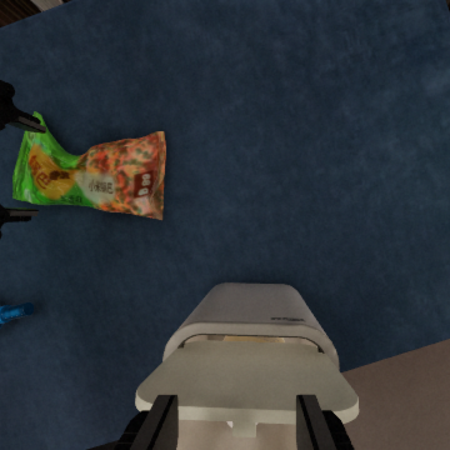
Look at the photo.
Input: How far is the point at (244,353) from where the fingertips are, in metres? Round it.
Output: 0.12m
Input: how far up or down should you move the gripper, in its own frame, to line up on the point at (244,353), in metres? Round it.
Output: down by 0.03m
